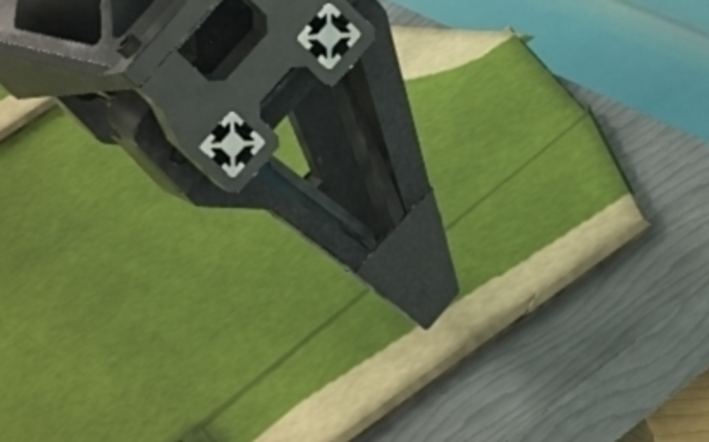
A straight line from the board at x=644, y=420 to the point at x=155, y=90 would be 19.0 centimetres long.
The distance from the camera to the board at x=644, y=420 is 72.1 centimetres.
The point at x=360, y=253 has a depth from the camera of 65.6 centimetres.
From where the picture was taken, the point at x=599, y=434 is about 68.8 centimetres away.
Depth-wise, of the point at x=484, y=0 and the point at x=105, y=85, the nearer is the point at x=105, y=85.
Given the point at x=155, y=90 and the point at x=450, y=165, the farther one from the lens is the point at x=450, y=165.
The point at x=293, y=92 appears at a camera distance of 62.7 centimetres.
